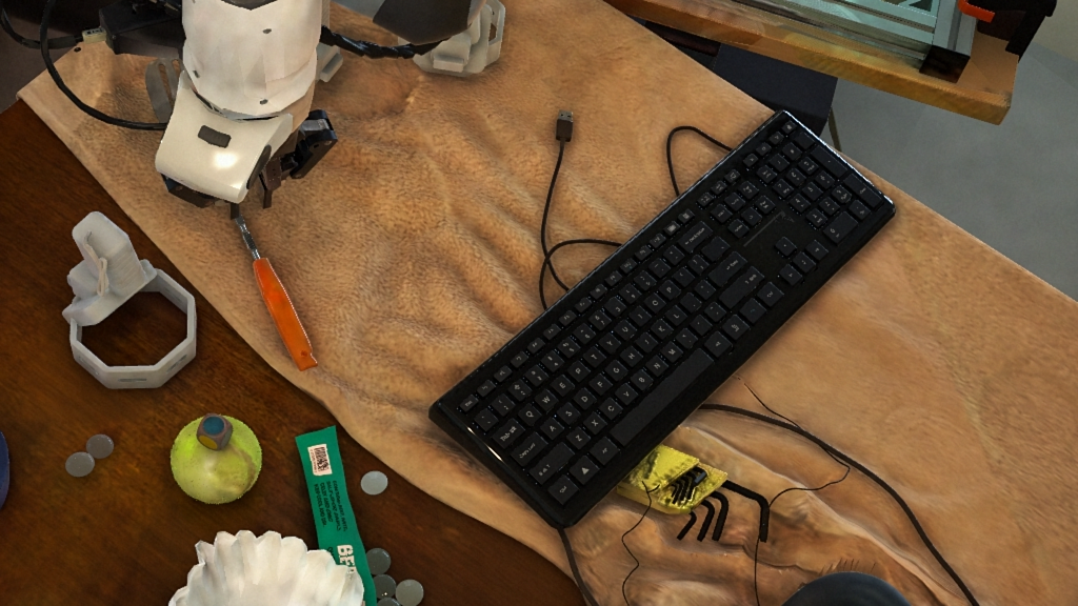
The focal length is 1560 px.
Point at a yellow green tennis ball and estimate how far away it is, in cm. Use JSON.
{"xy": [218, 485], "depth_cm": 110.5}
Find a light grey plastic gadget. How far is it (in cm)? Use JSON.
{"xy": [121, 271], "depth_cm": 113.2}
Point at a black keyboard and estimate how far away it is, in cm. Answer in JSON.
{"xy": [647, 323], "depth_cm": 124.2}
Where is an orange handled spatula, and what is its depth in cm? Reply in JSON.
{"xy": [286, 330], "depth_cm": 121.0}
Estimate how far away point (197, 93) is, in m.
1.035
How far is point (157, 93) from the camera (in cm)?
128.8
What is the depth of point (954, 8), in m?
1.523
